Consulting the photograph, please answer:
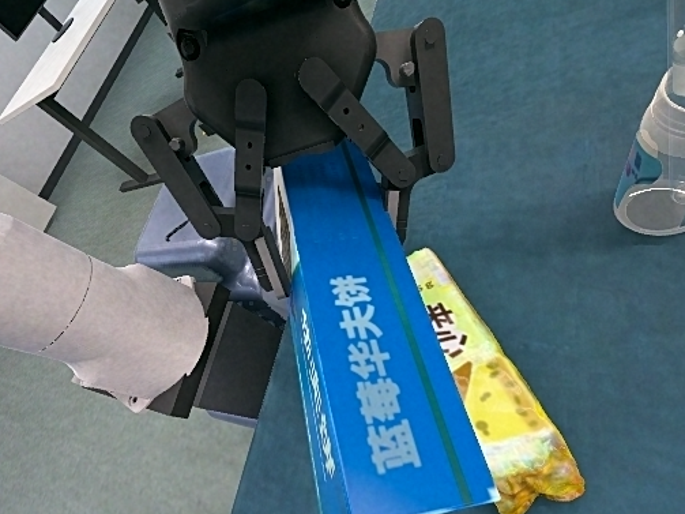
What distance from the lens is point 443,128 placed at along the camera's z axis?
16.8 cm

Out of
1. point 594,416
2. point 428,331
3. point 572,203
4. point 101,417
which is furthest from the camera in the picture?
point 101,417

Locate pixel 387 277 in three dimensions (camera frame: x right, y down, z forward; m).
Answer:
(0.018, 0.011, 0.153)

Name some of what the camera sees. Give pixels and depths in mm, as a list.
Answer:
- clear cup (680, 195): 246 mm

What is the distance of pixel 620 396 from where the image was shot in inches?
9.52

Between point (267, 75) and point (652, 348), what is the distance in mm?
299

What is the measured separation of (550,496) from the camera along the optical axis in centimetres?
20.6

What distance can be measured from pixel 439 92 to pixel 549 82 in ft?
1.046

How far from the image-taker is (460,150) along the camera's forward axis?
41.2 cm

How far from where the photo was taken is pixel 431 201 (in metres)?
0.394

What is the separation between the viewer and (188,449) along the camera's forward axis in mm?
1204

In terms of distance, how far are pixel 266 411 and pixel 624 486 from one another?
290 millimetres

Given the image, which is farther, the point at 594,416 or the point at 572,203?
the point at 572,203

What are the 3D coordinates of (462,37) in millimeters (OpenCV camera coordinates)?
(149, -274, 508)

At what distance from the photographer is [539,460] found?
20.3 cm

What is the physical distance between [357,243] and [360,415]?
7.8cm

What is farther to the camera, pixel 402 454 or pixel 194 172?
pixel 194 172

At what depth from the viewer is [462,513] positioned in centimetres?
23.6
